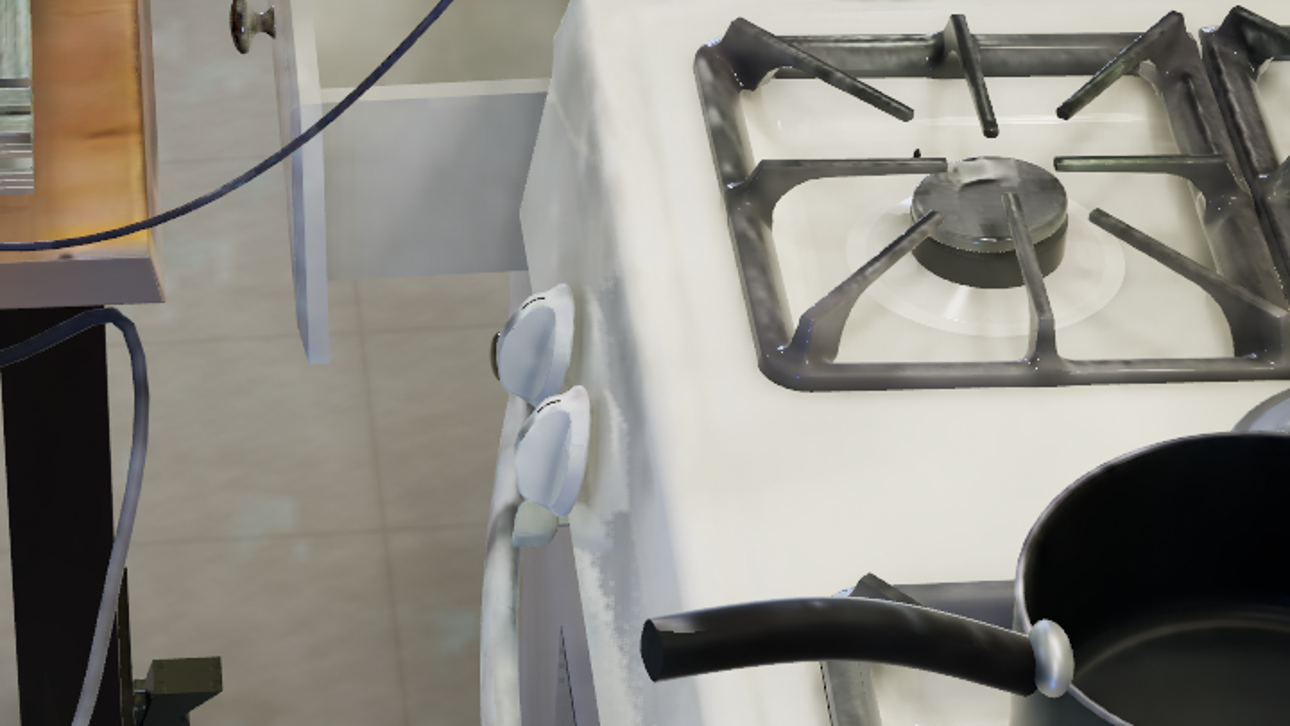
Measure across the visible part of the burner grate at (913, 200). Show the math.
True size ~ 22.8 cm
Edge pixels: (726, 205), (1250, 193)
Size in the image = sqrt((1250 - 726)**2 + (205 - 193)**2) = 524 px
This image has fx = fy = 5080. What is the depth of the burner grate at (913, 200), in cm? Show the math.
Distance from the camera = focal length * true size / size in the image = 5080 * 22.8 / 524 = 221.0 cm
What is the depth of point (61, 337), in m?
2.436
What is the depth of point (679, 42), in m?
2.303
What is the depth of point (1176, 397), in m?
2.093
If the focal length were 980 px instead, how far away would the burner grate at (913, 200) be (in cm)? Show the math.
Distance from the camera = focal length * true size / size in the image = 980 * 22.8 / 524 = 42.6 cm
